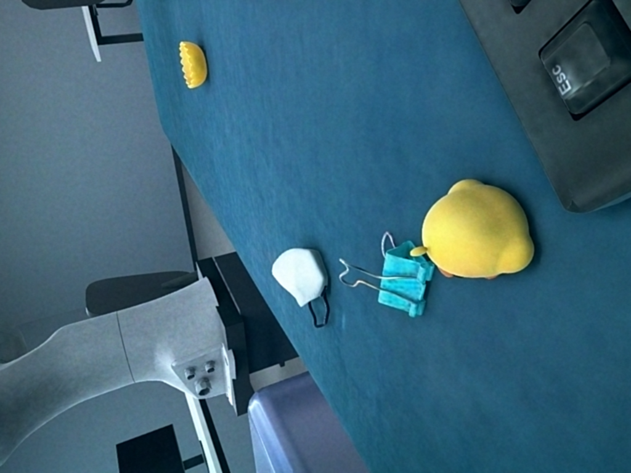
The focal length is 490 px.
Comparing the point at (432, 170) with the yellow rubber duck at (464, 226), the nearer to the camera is the yellow rubber duck at (464, 226).
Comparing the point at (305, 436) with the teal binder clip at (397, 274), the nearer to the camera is the teal binder clip at (397, 274).
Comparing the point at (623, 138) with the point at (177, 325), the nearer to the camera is the point at (623, 138).
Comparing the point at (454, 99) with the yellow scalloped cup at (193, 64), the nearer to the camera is the point at (454, 99).
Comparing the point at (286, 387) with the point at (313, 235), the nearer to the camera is the point at (313, 235).
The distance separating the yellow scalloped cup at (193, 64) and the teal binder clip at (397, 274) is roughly 14.8 inches.
